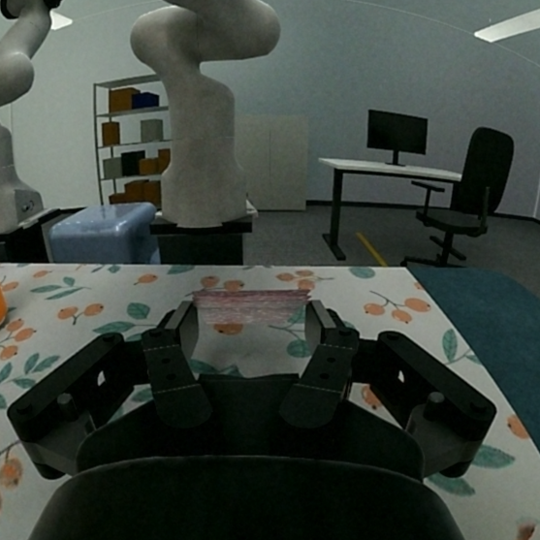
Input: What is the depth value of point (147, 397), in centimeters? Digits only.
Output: 17.0
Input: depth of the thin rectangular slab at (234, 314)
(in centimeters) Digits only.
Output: 18.1
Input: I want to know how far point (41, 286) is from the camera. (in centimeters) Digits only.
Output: 29.6
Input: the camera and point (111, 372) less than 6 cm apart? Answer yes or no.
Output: no
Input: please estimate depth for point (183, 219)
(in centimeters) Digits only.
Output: 46.7
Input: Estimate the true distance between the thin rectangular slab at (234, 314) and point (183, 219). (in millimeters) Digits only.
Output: 326
